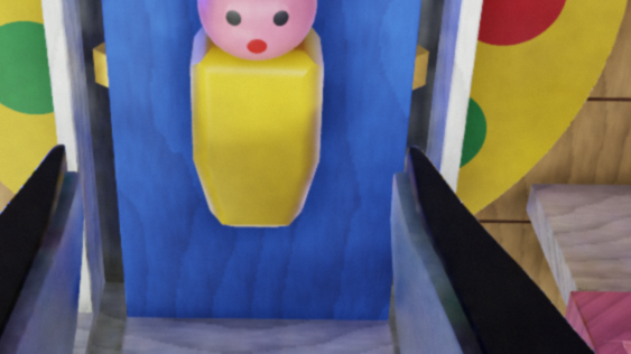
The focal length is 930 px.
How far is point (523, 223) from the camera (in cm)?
19.5
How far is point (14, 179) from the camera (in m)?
0.186
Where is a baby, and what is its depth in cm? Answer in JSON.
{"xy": [243, 47], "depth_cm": 12.0}
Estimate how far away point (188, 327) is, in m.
0.161
